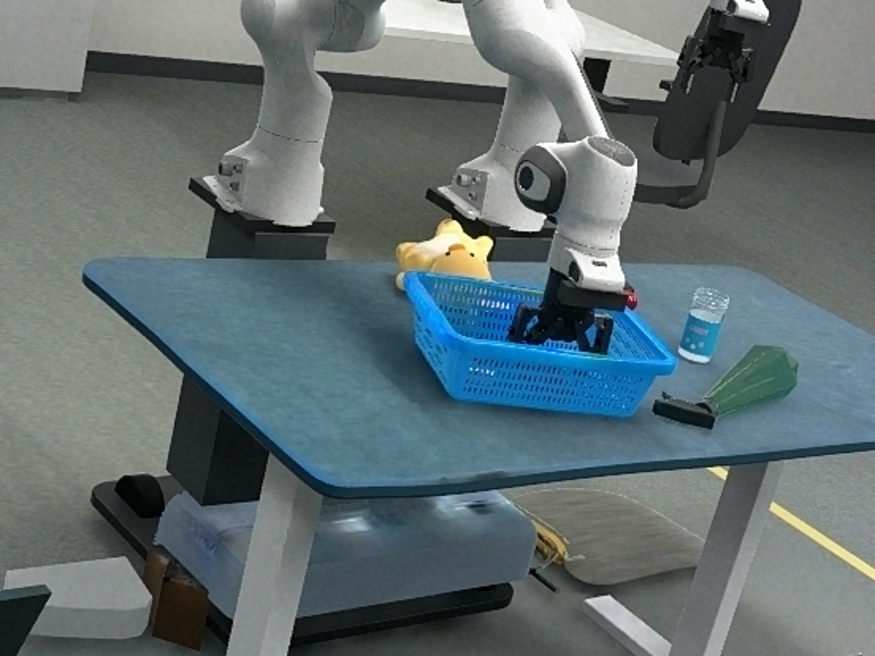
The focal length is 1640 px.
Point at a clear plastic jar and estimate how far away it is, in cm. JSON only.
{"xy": [707, 317], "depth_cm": 256.7}
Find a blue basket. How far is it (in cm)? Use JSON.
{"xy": [607, 390], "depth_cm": 224.5}
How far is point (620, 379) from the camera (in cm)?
224.0
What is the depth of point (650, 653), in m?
3.145
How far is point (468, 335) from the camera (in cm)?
237.9
